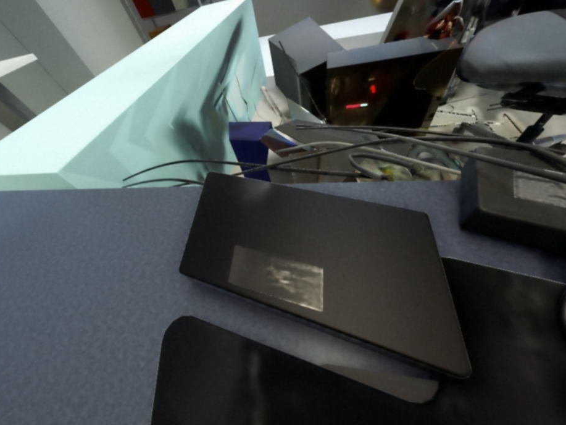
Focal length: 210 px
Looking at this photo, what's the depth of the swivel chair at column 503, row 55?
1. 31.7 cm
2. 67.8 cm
2
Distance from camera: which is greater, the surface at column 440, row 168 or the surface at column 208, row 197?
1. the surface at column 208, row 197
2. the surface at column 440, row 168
2
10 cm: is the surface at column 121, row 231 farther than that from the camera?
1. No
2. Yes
2
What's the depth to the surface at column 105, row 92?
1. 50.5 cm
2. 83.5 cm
2
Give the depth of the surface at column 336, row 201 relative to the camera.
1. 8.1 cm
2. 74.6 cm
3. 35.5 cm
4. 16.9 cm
4
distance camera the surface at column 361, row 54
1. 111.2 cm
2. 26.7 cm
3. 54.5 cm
1
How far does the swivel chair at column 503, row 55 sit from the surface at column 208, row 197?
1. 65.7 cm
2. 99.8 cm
2
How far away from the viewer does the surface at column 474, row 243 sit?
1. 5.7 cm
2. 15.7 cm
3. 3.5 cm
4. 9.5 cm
2
